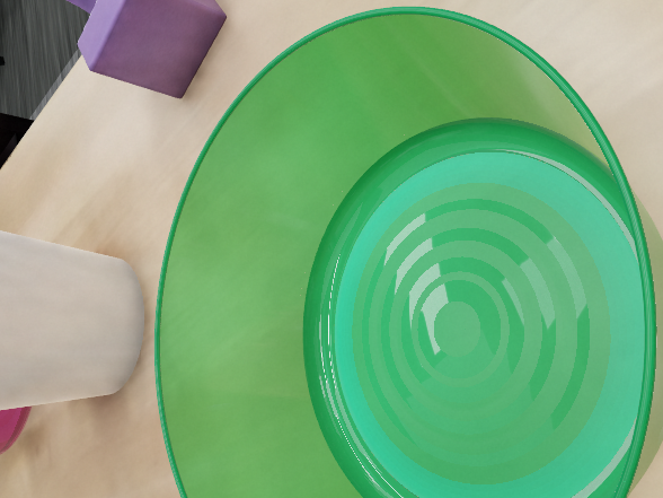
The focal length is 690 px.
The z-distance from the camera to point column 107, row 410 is 28.0cm.
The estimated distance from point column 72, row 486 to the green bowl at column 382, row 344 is 18.6cm.
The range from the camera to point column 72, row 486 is 29.3cm.
